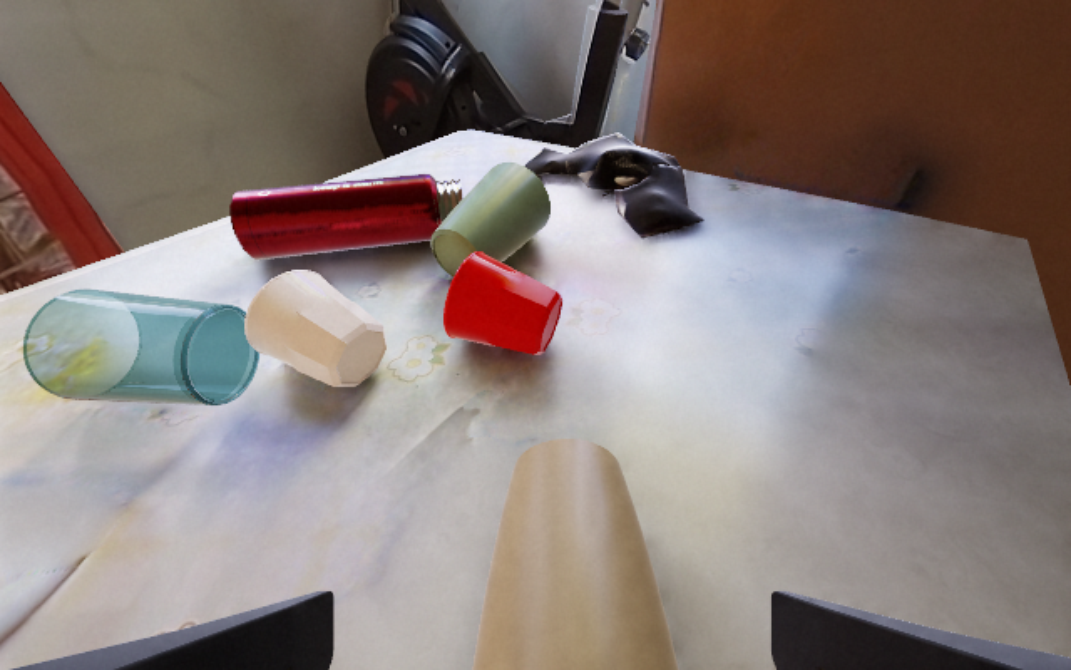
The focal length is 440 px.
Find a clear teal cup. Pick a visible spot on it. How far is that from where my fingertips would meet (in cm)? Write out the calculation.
Where the fingertips would meet: at (552, 622), depth ≈ 9.1 cm
Clear teal cup: at (79, 344), depth ≈ 24.8 cm
Ahead = object depth - fingertip depth = 24.8 - 9.1 = 15.7 cm
Right of the fingertips ≈ -25.8 cm
Down from the fingertips ≈ -5.4 cm
Straight-line distance = sqrt(ahead^2 + right^2 + down^2) = sqrt(15.7^2 + (-25.8)^2 + (-5.4)^2) = 30.7 cm
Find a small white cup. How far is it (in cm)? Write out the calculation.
Position in the image: (288, 302)
Opposite edges: (296, 369), (336, 289)
Apparent span = sqrt((336 - 296)^2 + (369 - 289)^2) = 89 px
Actual span ≈ 5.7 cm
Depth = focal length * actual span / apparent span = 440 * 5.7 / 89 = 28.2 cm
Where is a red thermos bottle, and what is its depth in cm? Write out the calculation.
Position in the image: (251, 216)
Opposite edges: (343, 180), (350, 249)
Apparent span = sqrt((350 - 343)^2 + (249 - 180)^2) = 69 px
Actual span ≈ 6.1 cm
Depth = focal length * actual span / apparent span = 440 * 6.1 / 69 = 38.9 cm
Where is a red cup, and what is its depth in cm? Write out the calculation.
Position in the image: (499, 288)
Opposite edges: (450, 286), (552, 337)
Apparent span = sqrt((552 - 450)^2 + (337 - 286)^2) = 114 px
Actual span ≈ 8.1 cm
Depth = focal length * actual span / apparent span = 440 * 8.1 / 114 = 31.3 cm
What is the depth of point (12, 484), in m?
0.248
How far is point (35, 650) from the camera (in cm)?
18.8
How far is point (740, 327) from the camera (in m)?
0.336
